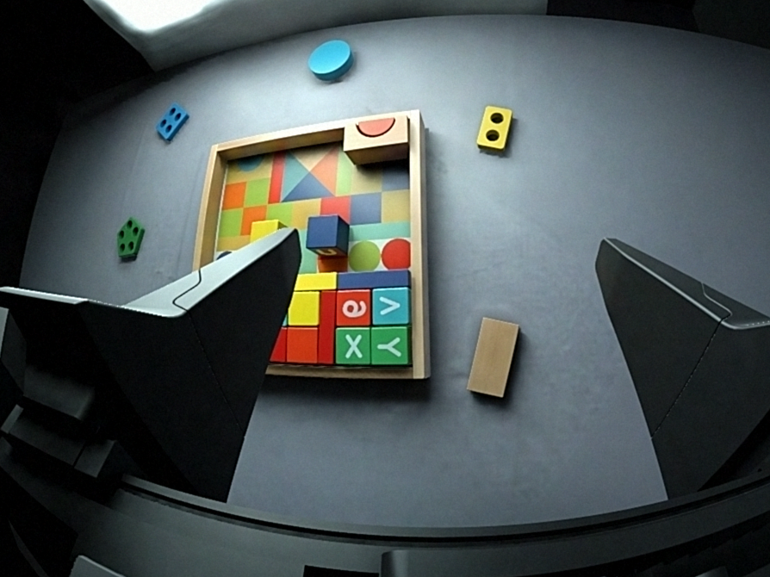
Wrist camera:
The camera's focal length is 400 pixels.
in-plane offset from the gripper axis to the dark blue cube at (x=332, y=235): 9 cm left and 10 cm down.
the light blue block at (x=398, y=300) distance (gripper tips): 20 cm.
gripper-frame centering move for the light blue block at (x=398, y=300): 3 cm left and 13 cm down.
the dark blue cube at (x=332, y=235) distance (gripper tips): 23 cm.
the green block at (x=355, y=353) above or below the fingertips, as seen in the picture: Below.
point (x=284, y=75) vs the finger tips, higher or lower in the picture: Higher.
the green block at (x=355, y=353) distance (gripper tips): 22 cm.
